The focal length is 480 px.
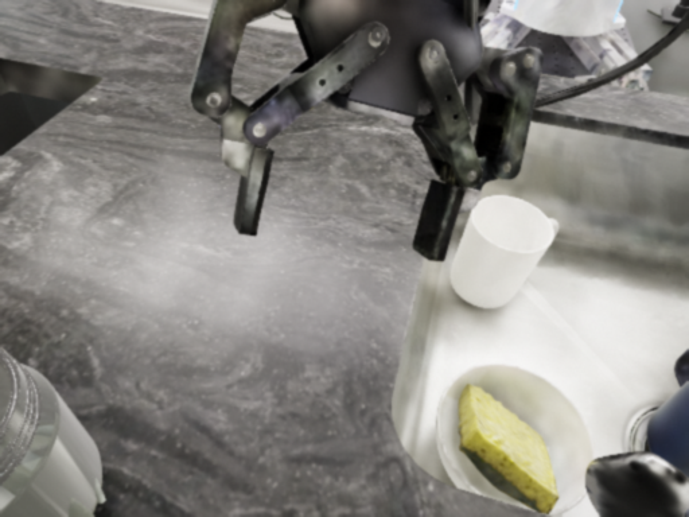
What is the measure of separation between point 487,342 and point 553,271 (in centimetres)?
13.5

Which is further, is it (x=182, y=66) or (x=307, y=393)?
(x=182, y=66)

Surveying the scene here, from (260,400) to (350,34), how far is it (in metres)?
0.191

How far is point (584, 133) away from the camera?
0.512 m

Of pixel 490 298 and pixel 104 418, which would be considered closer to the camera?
pixel 104 418

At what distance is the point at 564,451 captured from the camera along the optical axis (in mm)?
382

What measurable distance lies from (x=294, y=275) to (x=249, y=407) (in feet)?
0.322

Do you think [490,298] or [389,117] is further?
[490,298]

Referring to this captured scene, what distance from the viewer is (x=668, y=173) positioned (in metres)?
0.519

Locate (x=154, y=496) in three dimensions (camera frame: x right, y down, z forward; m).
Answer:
(-0.092, 0.114, 0.233)

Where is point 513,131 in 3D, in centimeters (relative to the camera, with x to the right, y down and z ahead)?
(7.8, -5.9, 22.4)

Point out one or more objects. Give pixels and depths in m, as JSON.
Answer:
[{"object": "yellow sponge", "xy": [497, 449], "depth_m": 0.323}, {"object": "white mug", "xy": [494, 267], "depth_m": 0.452}]

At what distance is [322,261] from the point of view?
0.341m

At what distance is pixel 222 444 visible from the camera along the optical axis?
0.251 metres

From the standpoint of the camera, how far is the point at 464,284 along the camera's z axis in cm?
49.1

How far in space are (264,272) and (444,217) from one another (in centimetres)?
14.8

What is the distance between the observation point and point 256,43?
57.6cm

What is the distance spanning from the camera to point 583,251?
56.6cm
